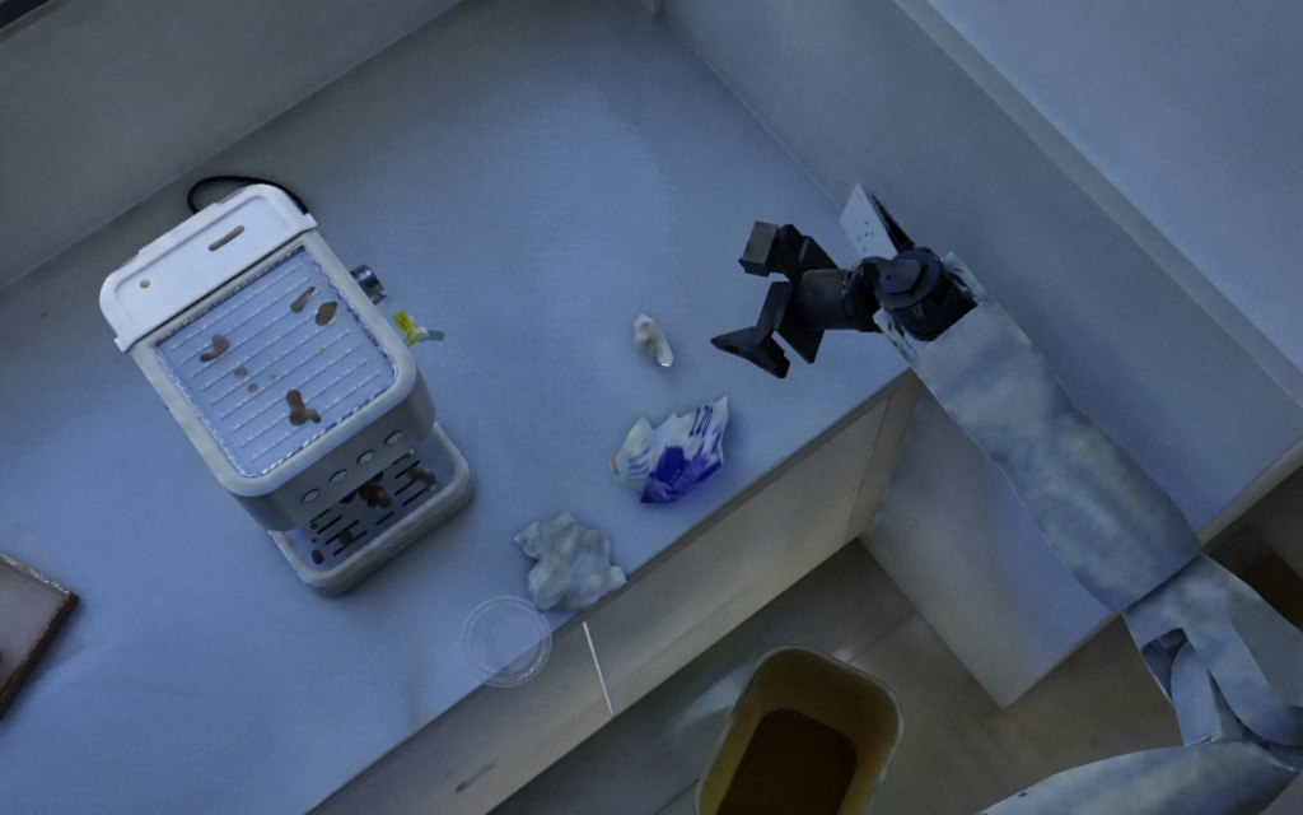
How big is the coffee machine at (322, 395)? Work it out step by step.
Actual size ≈ 37.0 cm
Opposite edges: (189, 217), (424, 532)
Size in pixels = √((424 - 189)² + (532 - 217)²) = 393 px
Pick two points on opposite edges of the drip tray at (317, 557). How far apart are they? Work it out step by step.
Actual size ≈ 16.9 cm
Opposite edges: (300, 555), (447, 456)
Size in pixels = √((447 - 300)² + (555 - 456)²) = 177 px
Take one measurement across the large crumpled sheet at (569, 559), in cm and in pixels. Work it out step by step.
Actual size ≈ 9.3 cm
Opposite edges: (556, 518), (585, 609)
Size in pixels = √((585 - 556)² + (609 - 518)²) = 96 px
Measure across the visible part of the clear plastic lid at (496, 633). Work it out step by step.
Actual size ≈ 8.8 cm
Opposite edges: (473, 610), (536, 673)
Size in pixels = √((536 - 473)² + (673 - 610)²) = 89 px
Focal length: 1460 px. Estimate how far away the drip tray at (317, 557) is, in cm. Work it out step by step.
Depth = focal length · actual size / size in pixels = 1460 · 16.9 / 177 = 139.4 cm
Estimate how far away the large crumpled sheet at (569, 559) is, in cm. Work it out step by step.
Depth = focal length · actual size / size in pixels = 1460 · 9.3 / 96 = 141.4 cm
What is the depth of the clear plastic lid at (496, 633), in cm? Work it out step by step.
Depth = focal length · actual size / size in pixels = 1460 · 8.8 / 89 = 144.4 cm
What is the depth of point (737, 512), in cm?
157.3
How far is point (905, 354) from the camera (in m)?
1.291
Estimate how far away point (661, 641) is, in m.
1.850
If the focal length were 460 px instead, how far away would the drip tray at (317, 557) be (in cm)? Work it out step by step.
Depth = focal length · actual size / size in pixels = 460 · 16.9 / 177 = 43.9 cm
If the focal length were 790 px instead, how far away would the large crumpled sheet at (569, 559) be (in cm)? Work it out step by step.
Depth = focal length · actual size / size in pixels = 790 · 9.3 / 96 = 76.5 cm
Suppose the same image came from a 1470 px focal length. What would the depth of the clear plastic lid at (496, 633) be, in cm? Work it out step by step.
Depth = focal length · actual size / size in pixels = 1470 · 8.8 / 89 = 145.3 cm
